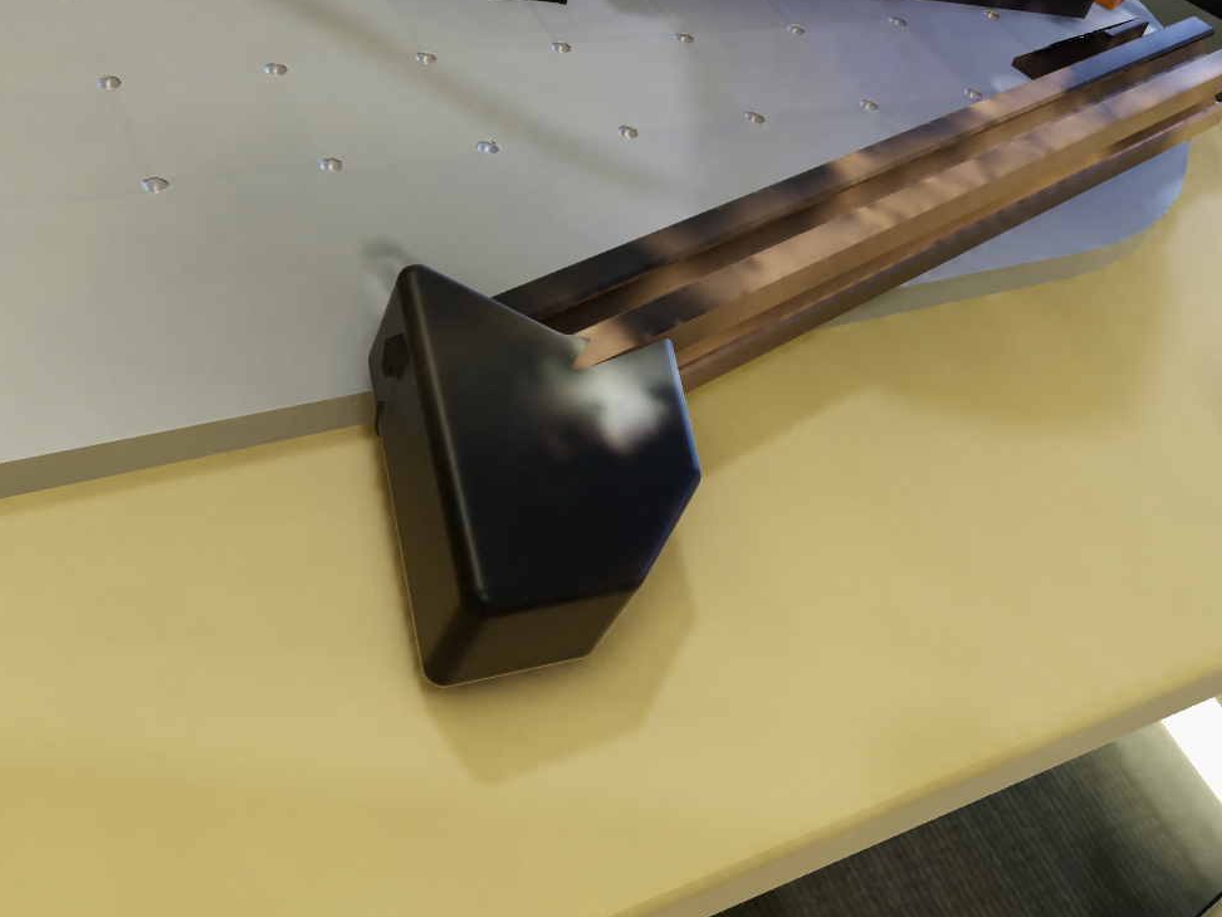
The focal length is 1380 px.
[INFO] range to the black angular block: 22.8cm
[INFO] width of the black angular block: 5.7cm
